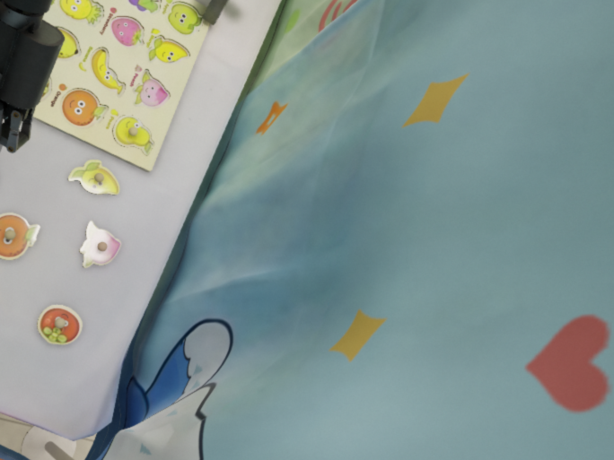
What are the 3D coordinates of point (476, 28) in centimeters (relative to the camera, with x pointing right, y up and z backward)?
(12.9, 15.5, -44.8)

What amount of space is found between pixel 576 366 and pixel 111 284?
61.0 centimetres

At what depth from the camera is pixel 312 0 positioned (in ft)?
2.970

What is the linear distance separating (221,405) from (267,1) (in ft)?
2.421

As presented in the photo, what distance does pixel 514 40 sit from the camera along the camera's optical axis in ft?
1.305

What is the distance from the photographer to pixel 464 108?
409 mm

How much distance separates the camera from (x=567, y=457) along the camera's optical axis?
241 mm

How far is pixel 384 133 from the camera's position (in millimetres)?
479

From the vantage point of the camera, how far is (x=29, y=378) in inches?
26.40

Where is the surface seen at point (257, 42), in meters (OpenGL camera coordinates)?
(-0.083, 0.311, -0.940)

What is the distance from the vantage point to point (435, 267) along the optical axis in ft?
1.215

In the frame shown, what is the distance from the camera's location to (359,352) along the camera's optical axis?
0.388 metres

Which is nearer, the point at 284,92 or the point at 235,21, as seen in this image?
the point at 284,92

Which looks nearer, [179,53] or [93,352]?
[93,352]

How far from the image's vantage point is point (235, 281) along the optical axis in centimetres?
58.6

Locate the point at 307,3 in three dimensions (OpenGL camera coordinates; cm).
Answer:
(0.0, 36.7, -91.9)

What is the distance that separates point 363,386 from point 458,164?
157 millimetres

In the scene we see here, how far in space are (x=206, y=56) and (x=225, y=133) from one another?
0.412 feet

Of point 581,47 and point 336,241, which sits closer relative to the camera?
point 581,47

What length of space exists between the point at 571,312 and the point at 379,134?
24.8 centimetres

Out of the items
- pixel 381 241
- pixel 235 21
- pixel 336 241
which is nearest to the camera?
pixel 381 241

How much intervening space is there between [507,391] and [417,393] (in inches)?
2.15

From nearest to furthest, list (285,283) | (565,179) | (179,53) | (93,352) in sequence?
(565,179) → (285,283) → (93,352) → (179,53)
